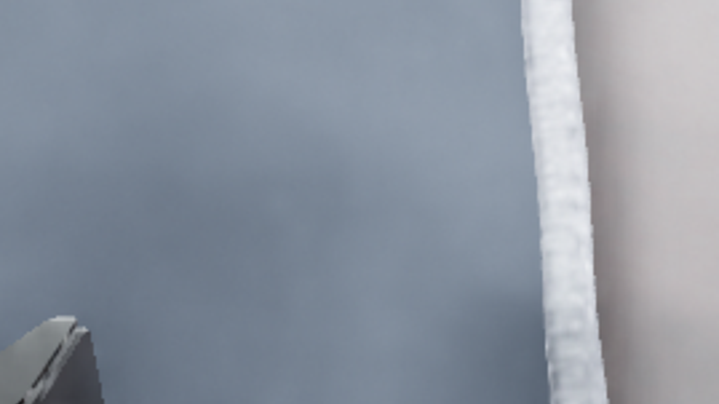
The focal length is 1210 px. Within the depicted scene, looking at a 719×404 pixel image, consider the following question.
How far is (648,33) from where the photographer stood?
154 mm

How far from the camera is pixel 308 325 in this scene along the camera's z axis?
13.6cm

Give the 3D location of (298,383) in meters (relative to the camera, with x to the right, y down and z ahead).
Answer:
(-0.007, 0.020, 0.133)

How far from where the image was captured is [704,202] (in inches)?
5.71

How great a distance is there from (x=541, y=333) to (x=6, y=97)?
0.068 metres

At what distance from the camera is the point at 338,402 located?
0.434 feet

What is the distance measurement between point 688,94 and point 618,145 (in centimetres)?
1.2

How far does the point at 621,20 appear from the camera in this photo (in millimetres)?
155

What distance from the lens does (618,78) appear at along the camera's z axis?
15.2cm

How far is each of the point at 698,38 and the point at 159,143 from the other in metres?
0.069

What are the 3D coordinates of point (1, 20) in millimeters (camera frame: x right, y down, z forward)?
(-44, -22, 150)

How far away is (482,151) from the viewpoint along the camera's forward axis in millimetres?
141

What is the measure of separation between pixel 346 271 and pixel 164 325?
0.021m

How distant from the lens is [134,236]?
13.8 cm

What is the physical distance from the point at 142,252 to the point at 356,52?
1.40 inches

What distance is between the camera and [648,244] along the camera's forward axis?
0.143 m

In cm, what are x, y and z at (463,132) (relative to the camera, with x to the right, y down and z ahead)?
(1.2, -0.8, 14.3)

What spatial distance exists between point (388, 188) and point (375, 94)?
1.2 cm
